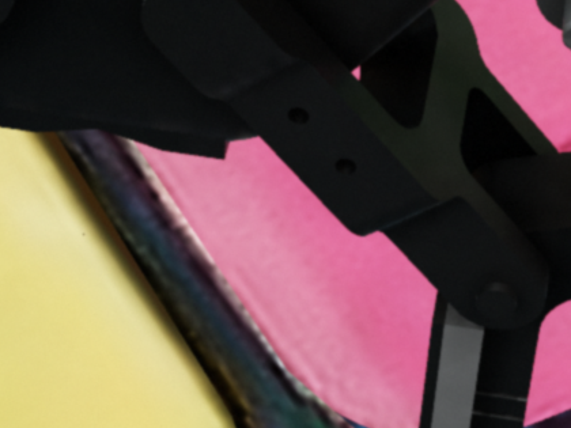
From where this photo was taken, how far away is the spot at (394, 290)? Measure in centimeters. 56.0 centimetres
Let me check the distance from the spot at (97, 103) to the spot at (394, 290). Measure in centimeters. 27.3 centimetres
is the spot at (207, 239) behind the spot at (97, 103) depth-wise yes
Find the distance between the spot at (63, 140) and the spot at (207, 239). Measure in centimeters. 4.2 centimetres
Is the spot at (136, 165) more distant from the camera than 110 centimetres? no
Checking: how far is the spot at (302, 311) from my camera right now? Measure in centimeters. 55.6 centimetres
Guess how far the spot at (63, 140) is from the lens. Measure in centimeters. 57.3 centimetres
